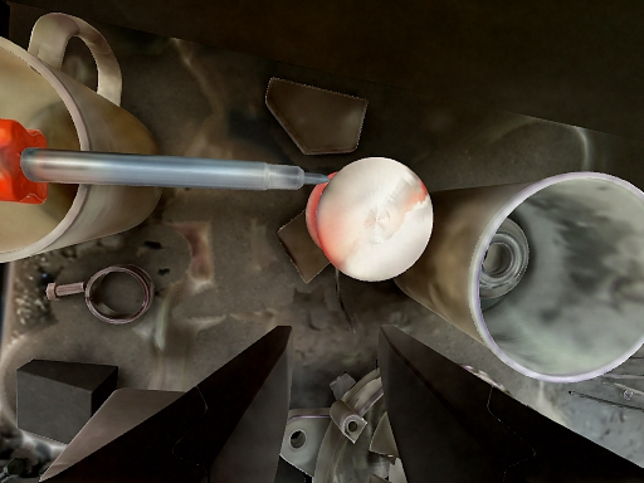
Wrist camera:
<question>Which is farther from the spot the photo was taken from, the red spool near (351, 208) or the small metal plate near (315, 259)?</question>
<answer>The small metal plate.</answer>
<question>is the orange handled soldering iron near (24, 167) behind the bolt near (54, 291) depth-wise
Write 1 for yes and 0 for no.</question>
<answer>0</answer>
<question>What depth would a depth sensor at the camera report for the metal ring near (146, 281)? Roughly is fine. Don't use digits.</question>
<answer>Twenty centimetres.</answer>
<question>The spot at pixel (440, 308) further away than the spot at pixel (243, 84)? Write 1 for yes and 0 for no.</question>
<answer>0</answer>
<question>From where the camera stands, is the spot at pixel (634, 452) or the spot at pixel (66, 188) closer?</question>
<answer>The spot at pixel (66, 188).</answer>
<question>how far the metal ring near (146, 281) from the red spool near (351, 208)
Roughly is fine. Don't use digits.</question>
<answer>Fourteen centimetres.</answer>
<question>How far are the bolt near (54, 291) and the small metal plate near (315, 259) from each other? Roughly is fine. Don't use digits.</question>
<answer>Fifteen centimetres.</answer>
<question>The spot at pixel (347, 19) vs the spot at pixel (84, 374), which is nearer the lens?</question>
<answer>The spot at pixel (84, 374).</answer>
